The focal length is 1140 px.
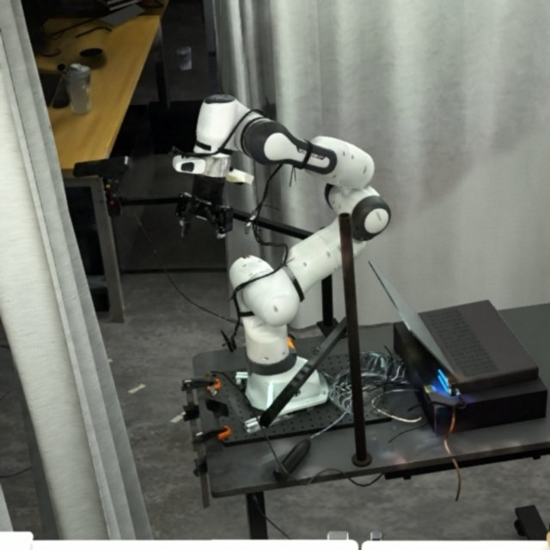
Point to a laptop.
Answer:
(474, 362)

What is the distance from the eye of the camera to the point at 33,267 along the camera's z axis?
2205 mm

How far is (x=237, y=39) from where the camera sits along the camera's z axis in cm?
433.4

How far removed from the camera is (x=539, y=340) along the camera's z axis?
327.4 cm

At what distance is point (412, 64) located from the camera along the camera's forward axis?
4.348 meters

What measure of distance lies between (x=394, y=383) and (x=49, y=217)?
1.193m

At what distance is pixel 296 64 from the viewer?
14.306 feet

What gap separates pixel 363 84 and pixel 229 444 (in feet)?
6.243

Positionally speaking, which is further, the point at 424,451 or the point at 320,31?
the point at 320,31

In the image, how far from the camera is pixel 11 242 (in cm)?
216.9

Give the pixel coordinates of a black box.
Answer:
(522,404)

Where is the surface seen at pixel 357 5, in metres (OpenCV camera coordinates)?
(0.307, -0.998, 4.235)

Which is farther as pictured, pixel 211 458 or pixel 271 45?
pixel 271 45

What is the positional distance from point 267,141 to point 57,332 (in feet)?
2.103

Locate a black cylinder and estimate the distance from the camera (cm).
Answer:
(293,461), 285.3 cm

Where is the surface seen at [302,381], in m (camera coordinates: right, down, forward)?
(0.061, 0.237, 2.557)

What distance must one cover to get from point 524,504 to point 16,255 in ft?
8.028

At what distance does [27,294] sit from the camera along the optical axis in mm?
2233

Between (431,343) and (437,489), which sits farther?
(437,489)

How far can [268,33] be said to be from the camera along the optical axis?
4425 mm
